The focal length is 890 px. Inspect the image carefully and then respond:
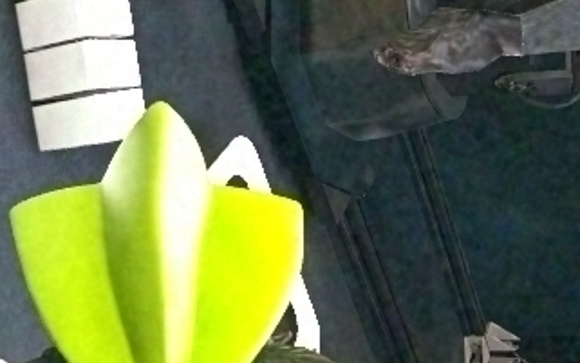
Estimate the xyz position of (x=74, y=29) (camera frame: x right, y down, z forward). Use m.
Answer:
(-0.091, -0.064, 0.369)

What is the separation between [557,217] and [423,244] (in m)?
0.117

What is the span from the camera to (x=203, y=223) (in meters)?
0.133

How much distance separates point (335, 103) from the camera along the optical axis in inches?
23.33

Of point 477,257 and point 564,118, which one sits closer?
point 564,118

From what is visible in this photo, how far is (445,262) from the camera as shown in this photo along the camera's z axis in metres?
0.883

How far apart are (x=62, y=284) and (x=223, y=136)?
1.371ft

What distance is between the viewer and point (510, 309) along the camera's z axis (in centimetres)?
92.5

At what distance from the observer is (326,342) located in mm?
640

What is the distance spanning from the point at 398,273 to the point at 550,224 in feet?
0.505

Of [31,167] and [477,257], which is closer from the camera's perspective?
[31,167]

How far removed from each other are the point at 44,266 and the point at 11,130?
0.266 meters

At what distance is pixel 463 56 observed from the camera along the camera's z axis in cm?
22.5

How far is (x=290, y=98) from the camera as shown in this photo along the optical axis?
1.838ft

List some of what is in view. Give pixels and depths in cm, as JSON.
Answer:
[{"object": "white sushi slice", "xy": [64, 69], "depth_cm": 37.5}]

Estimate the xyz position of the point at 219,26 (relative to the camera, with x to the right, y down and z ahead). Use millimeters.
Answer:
(-44, -95, 546)

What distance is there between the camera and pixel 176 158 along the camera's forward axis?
129 mm
